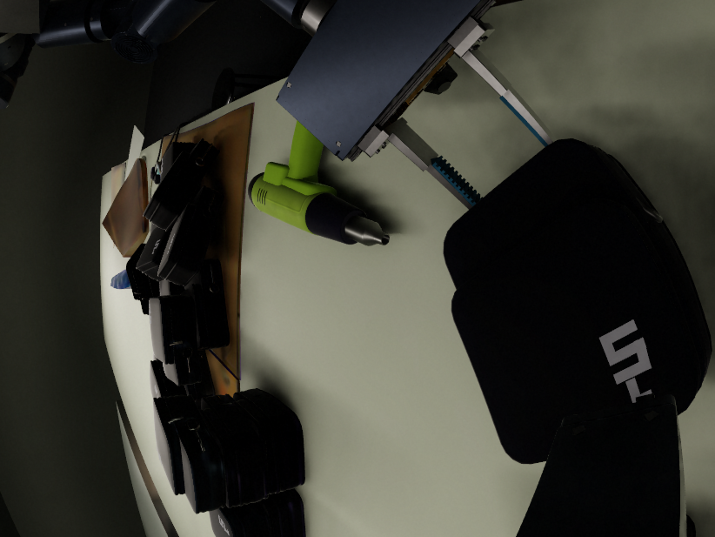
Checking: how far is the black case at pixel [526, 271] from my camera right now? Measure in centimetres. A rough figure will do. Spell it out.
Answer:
Twenty-one centimetres.
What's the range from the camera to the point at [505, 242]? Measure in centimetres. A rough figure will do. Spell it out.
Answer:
Twenty-four centimetres.
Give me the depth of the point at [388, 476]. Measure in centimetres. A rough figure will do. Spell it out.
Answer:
Forty-four centimetres.
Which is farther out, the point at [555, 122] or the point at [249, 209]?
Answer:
The point at [249, 209].
